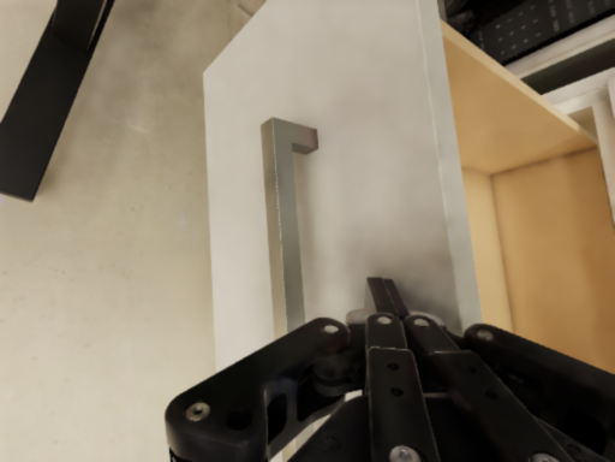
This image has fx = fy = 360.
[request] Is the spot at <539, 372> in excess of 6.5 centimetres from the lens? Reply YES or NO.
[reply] YES
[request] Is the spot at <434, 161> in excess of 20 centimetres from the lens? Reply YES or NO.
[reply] NO
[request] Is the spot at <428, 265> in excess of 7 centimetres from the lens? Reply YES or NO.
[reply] YES
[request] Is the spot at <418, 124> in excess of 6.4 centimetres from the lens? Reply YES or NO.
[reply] YES
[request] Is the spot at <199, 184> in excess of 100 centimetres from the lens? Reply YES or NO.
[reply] NO
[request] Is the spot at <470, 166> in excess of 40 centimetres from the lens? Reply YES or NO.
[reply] YES
